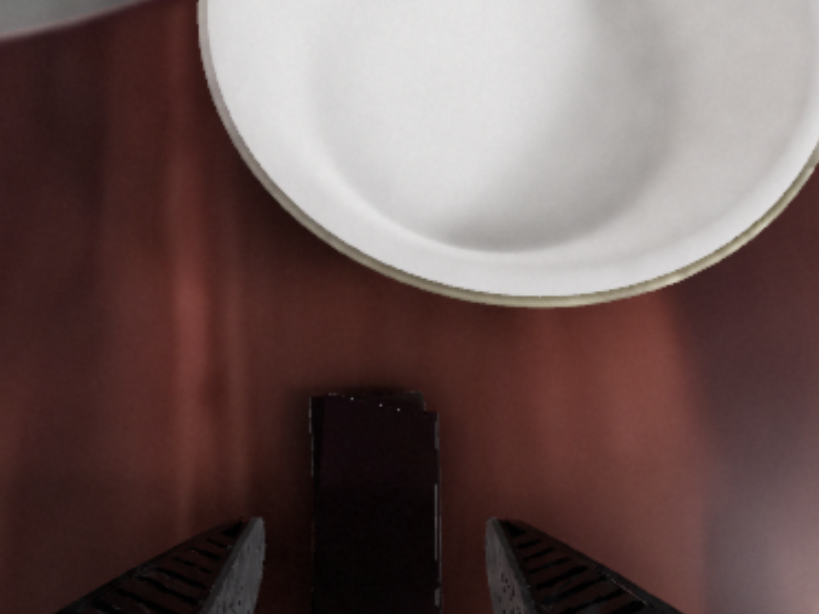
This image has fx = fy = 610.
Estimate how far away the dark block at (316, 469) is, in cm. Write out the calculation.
Real size ≈ 2.4 cm
Endpoints: (316, 395), (316, 521)
Apparent size = 521 - 395 = 126 px
Distance from the camera = focal length × real size / apparent size = 610 × 2.4 / 126 = 11.6 cm
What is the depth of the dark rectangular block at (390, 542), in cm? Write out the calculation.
Real size ≈ 2.3 cm
Endpoints: (315, 542), (437, 542)
Apparent size = 437 - 315 = 122 px
Distance from the camera = focal length × real size / apparent size = 610 × 2.3 / 122 = 11.5 cm
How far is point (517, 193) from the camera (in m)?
0.132
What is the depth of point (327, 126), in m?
0.131
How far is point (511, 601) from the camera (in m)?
0.089
